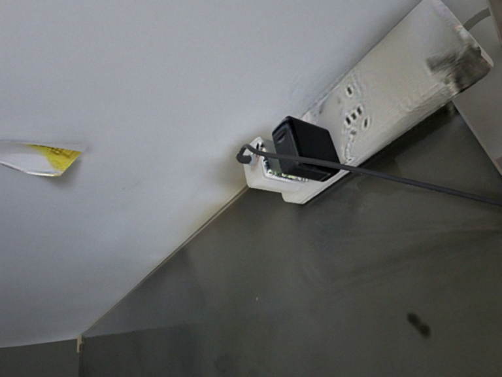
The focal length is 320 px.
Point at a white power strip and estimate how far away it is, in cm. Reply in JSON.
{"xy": [454, 59], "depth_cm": 22.2}
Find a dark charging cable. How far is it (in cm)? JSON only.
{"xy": [264, 154], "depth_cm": 24.2}
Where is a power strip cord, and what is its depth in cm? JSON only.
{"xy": [473, 22], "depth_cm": 23.0}
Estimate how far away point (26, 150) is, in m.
0.304
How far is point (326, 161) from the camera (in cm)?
23.0
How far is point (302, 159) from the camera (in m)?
0.234
